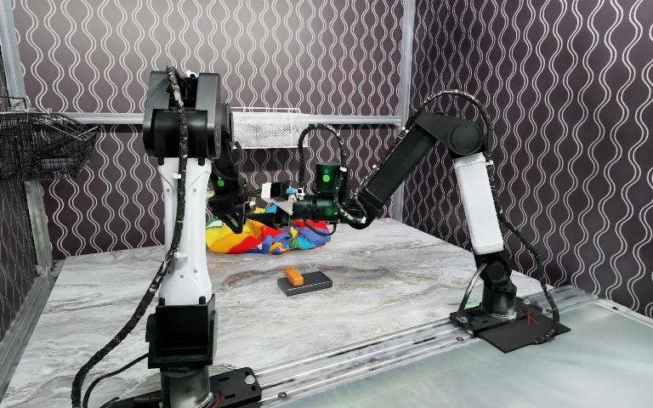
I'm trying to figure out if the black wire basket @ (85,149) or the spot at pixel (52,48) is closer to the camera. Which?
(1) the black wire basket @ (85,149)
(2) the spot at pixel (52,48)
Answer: 1
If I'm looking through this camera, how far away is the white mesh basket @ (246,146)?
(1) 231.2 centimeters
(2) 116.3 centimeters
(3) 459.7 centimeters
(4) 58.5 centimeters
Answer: 2
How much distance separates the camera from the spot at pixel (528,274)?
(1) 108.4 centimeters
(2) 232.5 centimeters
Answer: 1
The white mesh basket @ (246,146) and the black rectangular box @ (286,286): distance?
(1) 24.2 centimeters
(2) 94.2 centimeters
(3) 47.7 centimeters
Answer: 3
